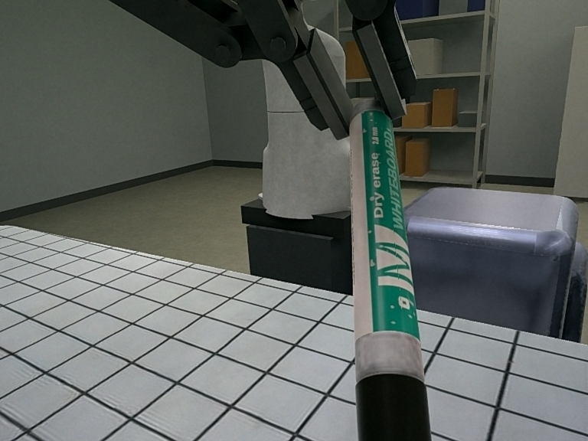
> How far from the camera would you say the marker @ [388, 266] is in metres? Roughly is fine.
Looks like 0.11 metres.
> Find the real distance, not the image one, between the spot at [455, 341] and the marker @ [388, 266]. In metres, please. Roughly is fine.
roughly 0.25 metres
> The spot at [195, 335] is how far from the camera in metres? Roughly is fine.
About 0.36 metres.
> Using depth, how far is the spot at [186, 11] from the spot at [370, 156] in metres? Roughly is fine.
I'd say 0.07 metres.
> What's the distance to the spot at [455, 341] from the camera position in metres? Roughly is fine.
I'd say 0.33 metres.
